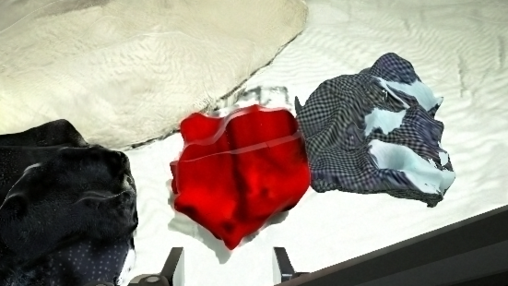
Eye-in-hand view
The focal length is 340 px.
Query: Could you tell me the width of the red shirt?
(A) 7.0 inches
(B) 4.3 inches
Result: (A)
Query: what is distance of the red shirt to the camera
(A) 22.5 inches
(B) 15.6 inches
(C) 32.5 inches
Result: (B)
